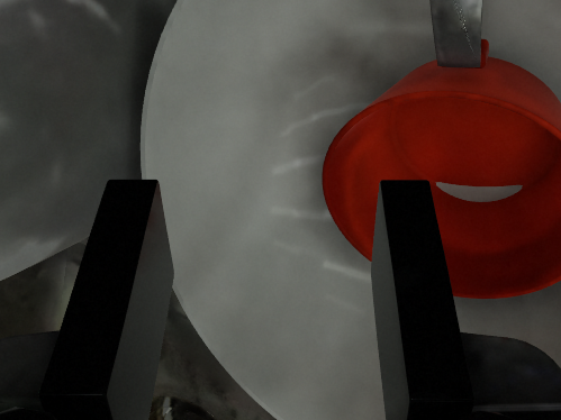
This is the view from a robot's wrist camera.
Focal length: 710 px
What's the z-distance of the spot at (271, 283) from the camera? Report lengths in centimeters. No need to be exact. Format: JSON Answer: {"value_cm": 24}
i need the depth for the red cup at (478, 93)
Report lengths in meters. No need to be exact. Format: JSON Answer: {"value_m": 0.18}
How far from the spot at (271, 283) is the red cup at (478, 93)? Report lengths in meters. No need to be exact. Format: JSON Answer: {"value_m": 0.10}
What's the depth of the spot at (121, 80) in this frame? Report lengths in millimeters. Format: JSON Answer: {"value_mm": 205}
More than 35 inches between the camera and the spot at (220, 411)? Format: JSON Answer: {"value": false}
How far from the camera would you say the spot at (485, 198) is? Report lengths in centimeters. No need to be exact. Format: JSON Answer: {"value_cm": 24}
